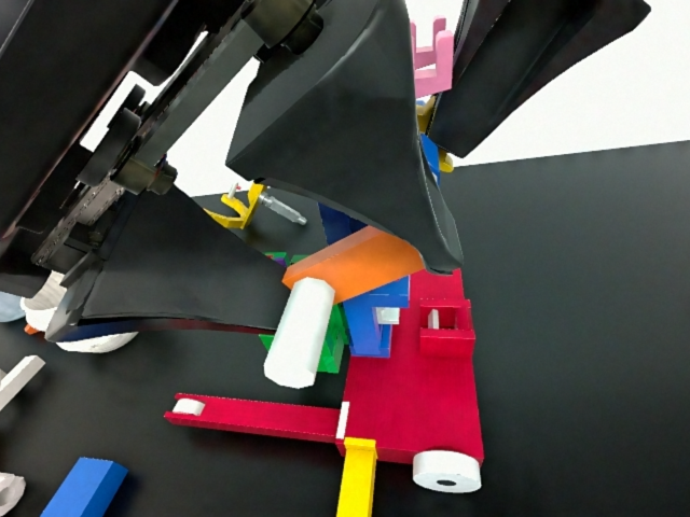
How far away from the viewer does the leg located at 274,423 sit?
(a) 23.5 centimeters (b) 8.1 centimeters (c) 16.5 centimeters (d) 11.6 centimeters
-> (a) 23.5 centimeters
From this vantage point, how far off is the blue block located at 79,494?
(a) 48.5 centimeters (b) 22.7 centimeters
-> (b) 22.7 centimeters
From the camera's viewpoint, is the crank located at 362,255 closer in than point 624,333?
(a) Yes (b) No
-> (a) Yes
